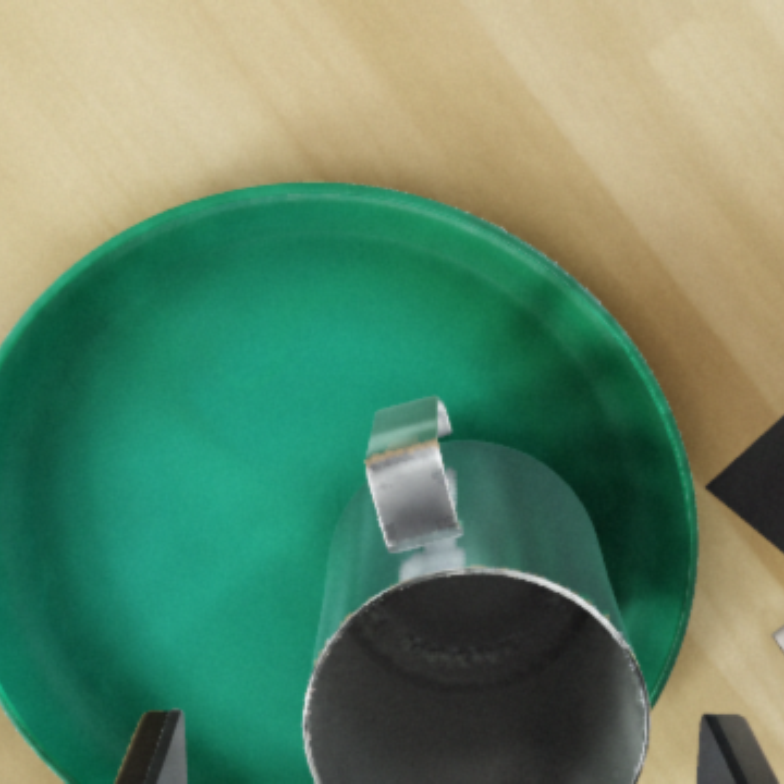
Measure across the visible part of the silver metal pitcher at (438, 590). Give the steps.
True size ~ 6.1 cm
Endpoints: (324, 590), (611, 590)
Size in the image = 611 - 324 = 287 px
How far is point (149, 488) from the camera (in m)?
0.294
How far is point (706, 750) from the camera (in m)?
0.184
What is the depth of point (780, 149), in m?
0.275
